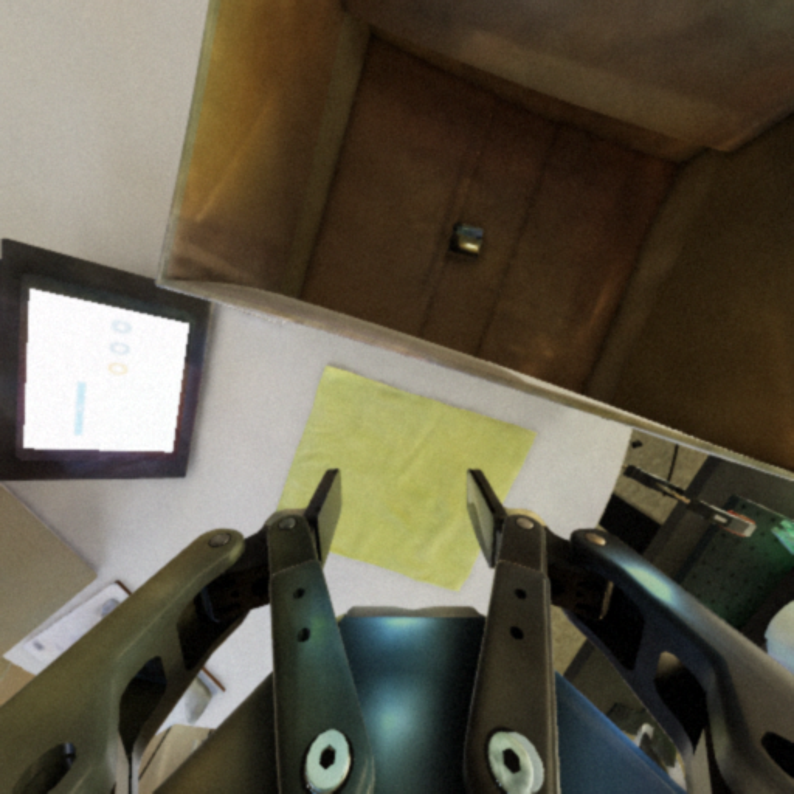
Q1. Relative to the gripper's current aim, how far over and up or down is the point at (720, 377)?
A1. 29.2 cm to the right; 3.0 cm up.

Q2. how far do I still have to push forward to be even with the point at (720, 377)
A2. 12.9 cm.

Q3. sideways + vertical offset from gripper axis to the point at (754, 37)
A3. 28.7 cm to the right; 30.3 cm up.

Q4. how much distance between gripper fingers and the point at (520, 479)
A4. 40.9 cm.

